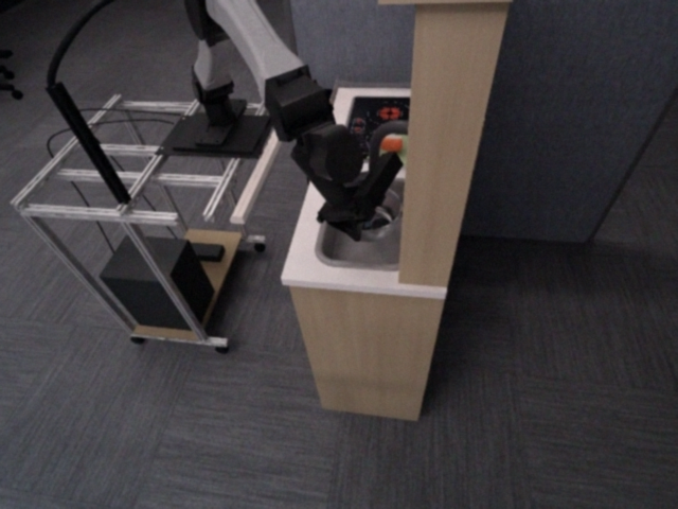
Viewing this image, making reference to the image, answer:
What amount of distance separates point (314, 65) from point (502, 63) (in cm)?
51.3

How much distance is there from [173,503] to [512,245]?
136.8cm

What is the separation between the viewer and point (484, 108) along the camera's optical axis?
430 millimetres

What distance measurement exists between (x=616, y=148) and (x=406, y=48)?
2.297ft

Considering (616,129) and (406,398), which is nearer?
(406,398)

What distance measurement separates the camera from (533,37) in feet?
3.38

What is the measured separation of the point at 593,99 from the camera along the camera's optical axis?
3.682ft

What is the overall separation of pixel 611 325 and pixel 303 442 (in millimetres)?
1027

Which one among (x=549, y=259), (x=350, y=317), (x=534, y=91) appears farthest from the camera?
(x=549, y=259)

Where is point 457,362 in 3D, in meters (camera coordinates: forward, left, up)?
(1.262, -0.364, -0.331)

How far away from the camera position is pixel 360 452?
111.4 cm

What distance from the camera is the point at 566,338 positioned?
4.222 feet

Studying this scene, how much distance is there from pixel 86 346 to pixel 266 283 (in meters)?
0.64

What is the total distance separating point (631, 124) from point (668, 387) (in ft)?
2.48

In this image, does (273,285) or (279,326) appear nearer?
(279,326)

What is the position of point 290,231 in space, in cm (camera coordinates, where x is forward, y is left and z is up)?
(167.7, 19.7, 9.3)

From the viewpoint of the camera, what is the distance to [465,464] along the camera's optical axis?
1.08m

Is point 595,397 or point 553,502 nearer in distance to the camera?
point 553,502

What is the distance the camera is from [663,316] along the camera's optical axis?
51.69 inches

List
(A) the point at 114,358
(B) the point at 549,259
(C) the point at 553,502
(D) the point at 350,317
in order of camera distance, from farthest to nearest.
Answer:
(B) the point at 549,259 → (A) the point at 114,358 → (C) the point at 553,502 → (D) the point at 350,317

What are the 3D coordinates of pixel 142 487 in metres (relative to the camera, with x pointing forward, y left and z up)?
(1.096, 0.525, -0.622)

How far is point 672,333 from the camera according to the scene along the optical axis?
1274mm

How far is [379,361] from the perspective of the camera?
0.91 metres
